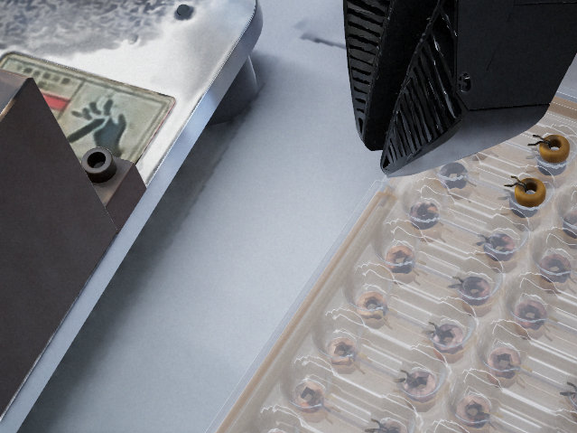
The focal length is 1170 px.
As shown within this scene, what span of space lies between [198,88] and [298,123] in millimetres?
55

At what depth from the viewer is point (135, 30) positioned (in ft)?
1.326

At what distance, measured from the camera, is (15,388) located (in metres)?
0.329

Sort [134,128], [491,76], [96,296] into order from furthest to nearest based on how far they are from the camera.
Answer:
[134,128] → [96,296] → [491,76]

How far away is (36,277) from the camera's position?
0.323 m

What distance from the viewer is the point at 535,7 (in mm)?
272

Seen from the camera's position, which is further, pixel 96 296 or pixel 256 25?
pixel 256 25

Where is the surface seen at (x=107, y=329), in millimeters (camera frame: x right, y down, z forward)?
(-61, 38, 391)

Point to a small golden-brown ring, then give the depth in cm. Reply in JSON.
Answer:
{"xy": [538, 183], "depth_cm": 36.9}

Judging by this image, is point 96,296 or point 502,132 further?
point 96,296

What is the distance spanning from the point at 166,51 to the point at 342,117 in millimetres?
71

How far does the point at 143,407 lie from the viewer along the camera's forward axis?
1.220 feet

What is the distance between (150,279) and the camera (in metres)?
0.400

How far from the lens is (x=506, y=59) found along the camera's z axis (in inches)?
11.00

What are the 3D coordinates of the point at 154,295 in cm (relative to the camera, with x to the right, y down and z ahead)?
(-4.5, 2.7, 39.6)

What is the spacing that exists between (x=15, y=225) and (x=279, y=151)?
135mm

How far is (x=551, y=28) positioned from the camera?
0.279 metres

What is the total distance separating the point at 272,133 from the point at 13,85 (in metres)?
0.146
